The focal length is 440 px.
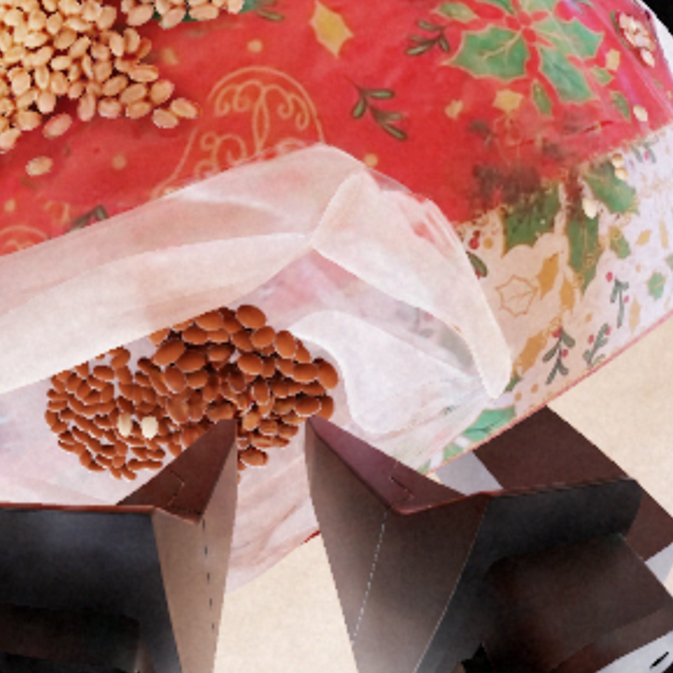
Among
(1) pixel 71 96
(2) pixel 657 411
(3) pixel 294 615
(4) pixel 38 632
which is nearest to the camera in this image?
(4) pixel 38 632

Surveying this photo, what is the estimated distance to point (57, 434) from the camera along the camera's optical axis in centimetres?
14.1

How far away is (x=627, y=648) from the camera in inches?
1.06

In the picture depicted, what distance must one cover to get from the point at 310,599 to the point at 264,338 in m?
1.37

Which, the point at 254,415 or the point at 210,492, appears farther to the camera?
the point at 254,415

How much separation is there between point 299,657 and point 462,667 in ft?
5.72

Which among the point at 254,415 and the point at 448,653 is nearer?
the point at 448,653

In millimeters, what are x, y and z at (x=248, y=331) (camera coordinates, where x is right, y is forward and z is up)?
(-30, 146, 2)

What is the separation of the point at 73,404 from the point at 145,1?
150 millimetres

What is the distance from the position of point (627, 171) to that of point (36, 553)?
24.0 centimetres

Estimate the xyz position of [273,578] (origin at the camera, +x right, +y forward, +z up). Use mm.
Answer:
(-168, 1166, -726)

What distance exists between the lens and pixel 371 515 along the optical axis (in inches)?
2.63

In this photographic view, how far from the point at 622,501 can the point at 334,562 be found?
0.06m

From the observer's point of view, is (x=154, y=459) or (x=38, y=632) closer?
(x=38, y=632)

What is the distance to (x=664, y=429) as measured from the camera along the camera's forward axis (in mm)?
1413

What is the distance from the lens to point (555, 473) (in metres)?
0.44

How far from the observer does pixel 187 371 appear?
143mm

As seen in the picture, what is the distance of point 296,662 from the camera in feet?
4.41

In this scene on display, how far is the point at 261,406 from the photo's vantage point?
154 millimetres

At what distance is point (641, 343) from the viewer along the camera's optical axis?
1.23 metres

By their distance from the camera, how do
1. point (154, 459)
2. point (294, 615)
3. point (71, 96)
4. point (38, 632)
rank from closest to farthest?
point (38, 632), point (71, 96), point (154, 459), point (294, 615)

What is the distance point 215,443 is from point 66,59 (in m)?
0.14

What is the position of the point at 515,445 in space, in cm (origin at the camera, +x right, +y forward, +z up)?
(22.4, 49.8, -12.3)
